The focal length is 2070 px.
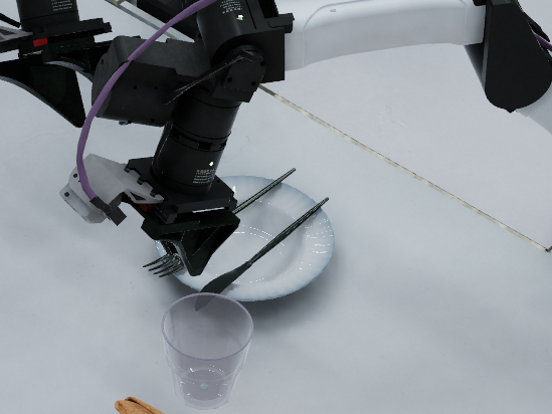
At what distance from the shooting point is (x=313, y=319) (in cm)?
204.8

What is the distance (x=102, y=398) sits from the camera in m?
1.96

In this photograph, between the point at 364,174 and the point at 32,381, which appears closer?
the point at 32,381

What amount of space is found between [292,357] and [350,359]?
5.7 cm

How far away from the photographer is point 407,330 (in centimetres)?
204.3

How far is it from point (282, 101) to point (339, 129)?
0.08 m

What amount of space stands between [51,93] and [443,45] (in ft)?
1.74

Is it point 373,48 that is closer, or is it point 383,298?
point 373,48

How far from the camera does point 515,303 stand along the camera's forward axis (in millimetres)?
2077

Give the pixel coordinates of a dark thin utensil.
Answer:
(242, 205)

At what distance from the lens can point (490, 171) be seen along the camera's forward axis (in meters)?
2.22

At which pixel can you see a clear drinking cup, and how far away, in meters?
(214,367), 1.892 meters

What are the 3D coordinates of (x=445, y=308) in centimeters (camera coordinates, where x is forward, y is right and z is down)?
(206.7, 17.0, 10.2)

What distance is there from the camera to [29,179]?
85.76 inches

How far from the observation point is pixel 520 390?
199.1 cm

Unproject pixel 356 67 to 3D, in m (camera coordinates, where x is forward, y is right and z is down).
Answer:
(2.336, 0.091, -0.157)

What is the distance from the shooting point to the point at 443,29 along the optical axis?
5.892 ft

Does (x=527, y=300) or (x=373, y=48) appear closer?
(x=373, y=48)

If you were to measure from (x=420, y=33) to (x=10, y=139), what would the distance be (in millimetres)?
598
